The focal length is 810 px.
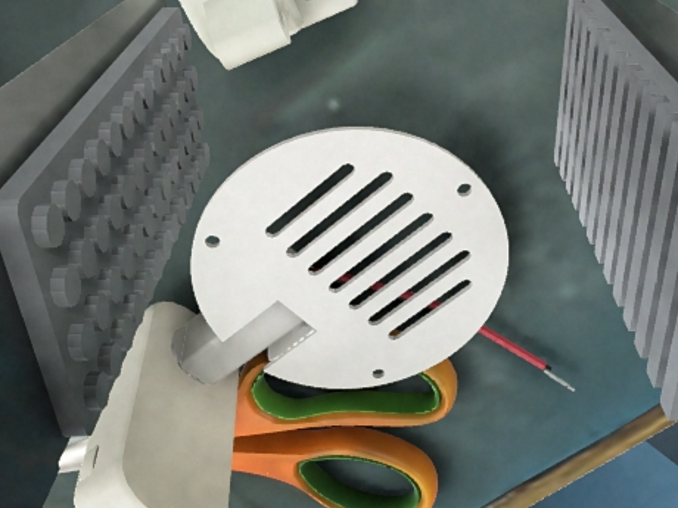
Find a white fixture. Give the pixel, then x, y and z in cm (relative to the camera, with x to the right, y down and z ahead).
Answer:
(270, 304), at (-1.8, 1.4, 21.8)

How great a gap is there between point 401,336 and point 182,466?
0.07 m

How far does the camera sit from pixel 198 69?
8.54 inches

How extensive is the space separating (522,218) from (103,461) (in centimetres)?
12.7

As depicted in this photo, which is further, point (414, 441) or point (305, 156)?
point (414, 441)

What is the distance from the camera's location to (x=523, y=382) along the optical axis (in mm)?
249

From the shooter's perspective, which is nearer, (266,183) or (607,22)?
(607,22)

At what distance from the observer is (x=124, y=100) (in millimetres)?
79

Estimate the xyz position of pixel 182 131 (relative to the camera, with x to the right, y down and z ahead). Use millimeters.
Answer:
(-19, -14, 98)

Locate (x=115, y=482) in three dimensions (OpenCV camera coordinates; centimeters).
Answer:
(-5.5, 5.7, 20.0)

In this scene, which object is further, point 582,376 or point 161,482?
point 582,376

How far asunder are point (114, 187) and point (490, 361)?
189 mm

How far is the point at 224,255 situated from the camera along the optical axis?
0.21 m

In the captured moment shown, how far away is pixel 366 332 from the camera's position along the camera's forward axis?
22.6 cm

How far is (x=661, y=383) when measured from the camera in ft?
0.22

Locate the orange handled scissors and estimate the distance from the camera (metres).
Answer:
(255, 441), 0.285 metres

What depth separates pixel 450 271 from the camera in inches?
8.50

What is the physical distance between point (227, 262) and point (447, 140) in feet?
0.21

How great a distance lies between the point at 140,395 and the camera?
0.22m
